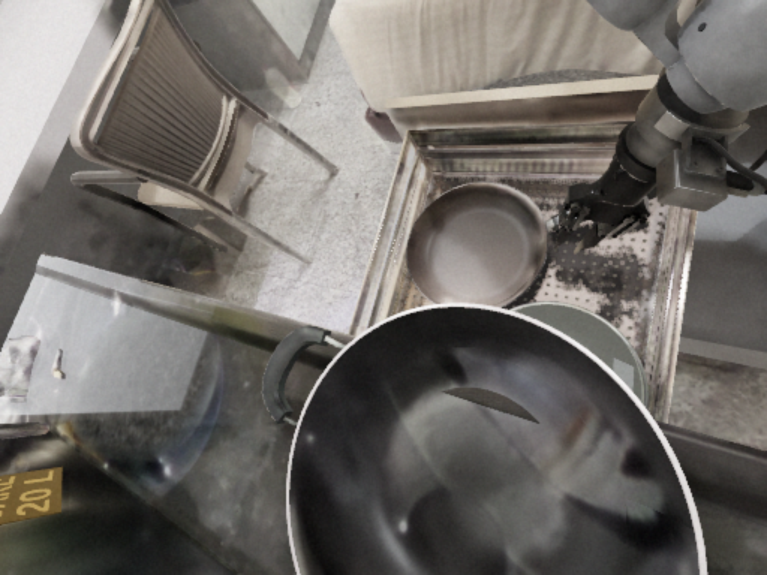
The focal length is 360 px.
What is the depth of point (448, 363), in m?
0.28
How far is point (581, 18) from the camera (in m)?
0.59
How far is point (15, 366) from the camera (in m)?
0.54
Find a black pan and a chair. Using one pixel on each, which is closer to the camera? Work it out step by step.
Black pan: at (623, 488), depth ~ 20.8 cm
Chair: at (162, 134), depth ~ 87.8 cm
Compare the depths: 20.8 < 87.8
Closer to the camera: black pan
